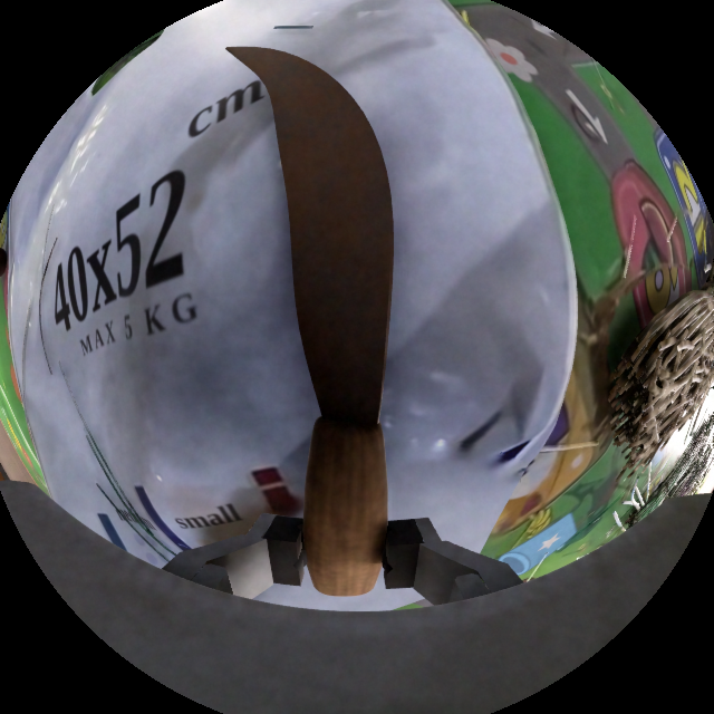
1. Estimate the camera's range to the spot at (285, 326).
A) 0.04 metres
B) 0.07 metres
B
2. Give me the range from the camera to the curved knife at (356, 261).
A) 0.05 metres
B) 0.02 metres
C) 0.03 metres
A
3. How much distance separates the camera from the spot at (114, 401)?
A) 0.09 metres
B) 0.16 metres
A
4. Please estimate how far the spot at (114, 401) lies from the curved knife at (356, 261).
A) 0.14 metres
B) 0.08 metres
A
5. Find the distance between the spot at (312, 634) and the camera. [metres] A rough figure will do.
0.02 metres
6. What distance separates the spot at (401, 592) from the camera?
A) 0.14 metres
B) 0.08 metres
C) 0.23 metres
D) 0.39 metres
A
